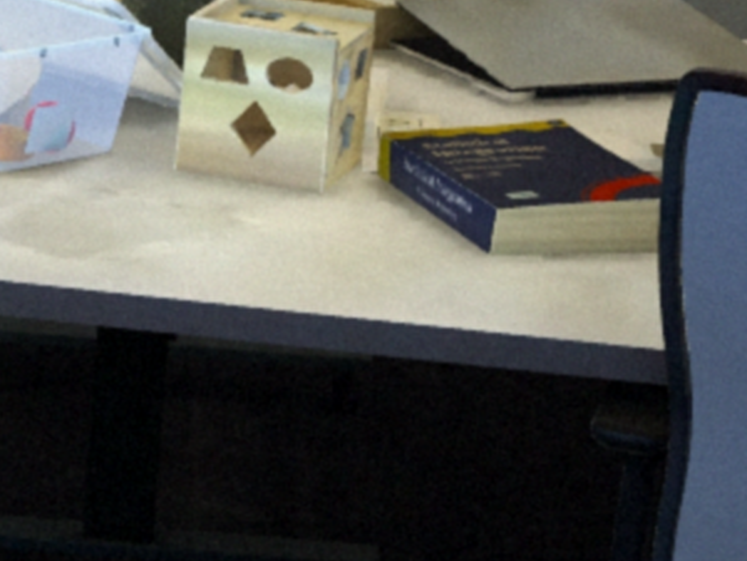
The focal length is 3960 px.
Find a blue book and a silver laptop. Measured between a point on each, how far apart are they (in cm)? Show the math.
Blue book: pixel (581, 197), depth ≈ 338.5 cm
Silver laptop: pixel (656, 28), depth ≈ 408.2 cm
Difference across the image ≈ 24.4 cm
Depth difference = 408.2 - 338.5 = 69.7 cm
Total distance = sqrt(difference across the image^2 + depth difference^2) = sqrt(24.4^2 + 69.7^2) = 73.8 cm
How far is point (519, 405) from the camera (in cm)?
541.4
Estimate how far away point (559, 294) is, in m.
3.258
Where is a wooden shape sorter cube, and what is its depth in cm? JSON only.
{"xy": [241, 100], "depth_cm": 349.8}
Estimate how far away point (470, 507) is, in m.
4.996
